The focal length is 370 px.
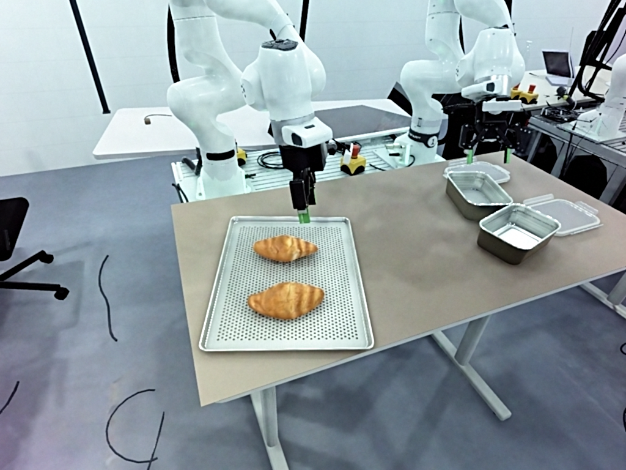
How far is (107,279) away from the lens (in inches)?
78.86

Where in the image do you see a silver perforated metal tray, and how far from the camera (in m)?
(209, 328), 0.678 m

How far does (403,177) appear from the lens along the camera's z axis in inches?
46.51

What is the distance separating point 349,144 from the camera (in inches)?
28.77

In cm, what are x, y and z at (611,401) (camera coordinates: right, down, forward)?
(125.1, 69.6, 153.7)

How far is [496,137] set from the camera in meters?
0.963

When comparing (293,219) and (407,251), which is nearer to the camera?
(407,251)

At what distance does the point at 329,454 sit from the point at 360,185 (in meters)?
0.978

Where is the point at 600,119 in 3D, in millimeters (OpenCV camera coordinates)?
(1455, -587, 1858)

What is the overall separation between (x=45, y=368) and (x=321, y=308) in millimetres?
1500

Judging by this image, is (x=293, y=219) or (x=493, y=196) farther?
(x=493, y=196)

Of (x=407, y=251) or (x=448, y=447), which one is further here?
(x=448, y=447)

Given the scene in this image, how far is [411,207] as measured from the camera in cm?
104.1

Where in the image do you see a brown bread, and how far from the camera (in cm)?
(276,248), 81.5 cm

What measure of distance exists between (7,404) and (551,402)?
218.7cm

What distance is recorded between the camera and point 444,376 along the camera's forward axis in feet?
5.258

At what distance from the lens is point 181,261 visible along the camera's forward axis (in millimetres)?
826

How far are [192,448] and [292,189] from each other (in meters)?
1.134

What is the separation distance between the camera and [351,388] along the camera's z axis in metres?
1.544
